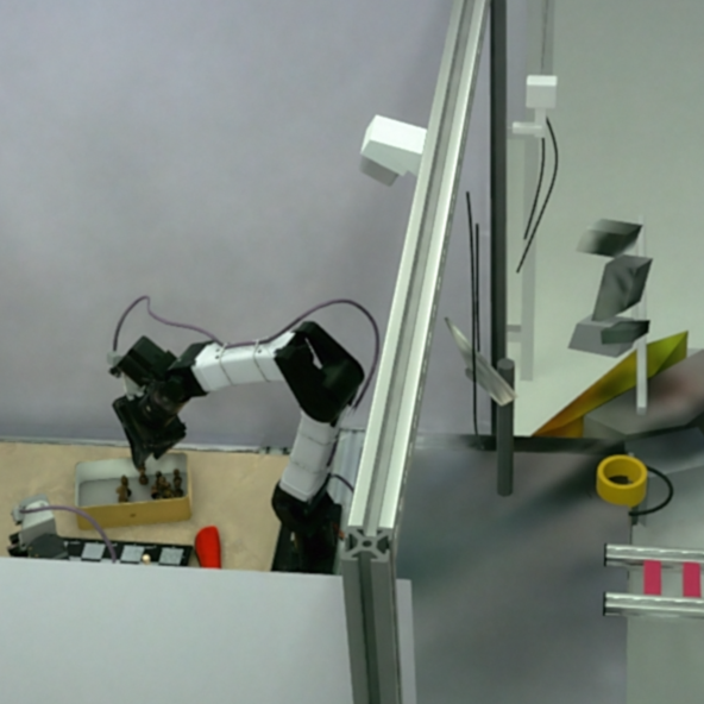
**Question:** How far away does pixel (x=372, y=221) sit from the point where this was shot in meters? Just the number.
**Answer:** 2.82

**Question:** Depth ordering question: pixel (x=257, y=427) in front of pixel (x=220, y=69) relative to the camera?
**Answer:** nope

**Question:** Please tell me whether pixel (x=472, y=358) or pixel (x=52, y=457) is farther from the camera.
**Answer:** pixel (x=52, y=457)

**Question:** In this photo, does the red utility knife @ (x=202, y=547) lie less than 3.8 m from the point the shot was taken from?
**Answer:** yep

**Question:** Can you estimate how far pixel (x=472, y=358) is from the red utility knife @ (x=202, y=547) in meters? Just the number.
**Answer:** 0.57

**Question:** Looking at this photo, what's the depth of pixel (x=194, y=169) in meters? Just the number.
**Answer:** 2.79

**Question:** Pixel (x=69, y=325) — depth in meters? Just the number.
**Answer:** 3.02

